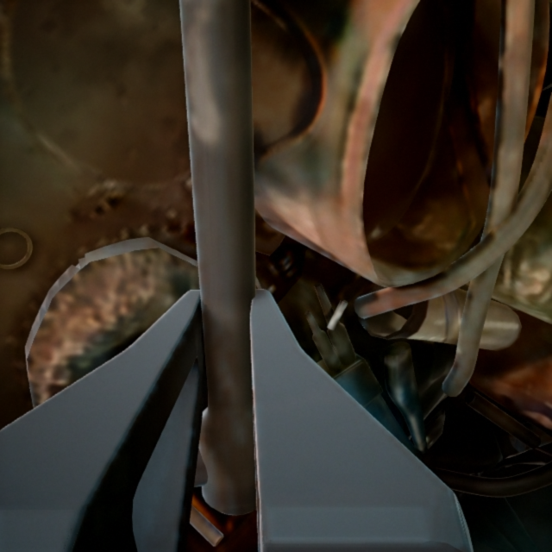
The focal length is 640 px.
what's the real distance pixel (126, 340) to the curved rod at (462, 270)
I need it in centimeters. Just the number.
21.5
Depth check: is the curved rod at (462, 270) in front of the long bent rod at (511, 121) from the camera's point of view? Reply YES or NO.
NO.
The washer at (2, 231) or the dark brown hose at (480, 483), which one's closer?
washer
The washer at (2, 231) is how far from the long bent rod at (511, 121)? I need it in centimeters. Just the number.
29.3
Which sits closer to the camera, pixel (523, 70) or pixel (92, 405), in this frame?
pixel (92, 405)
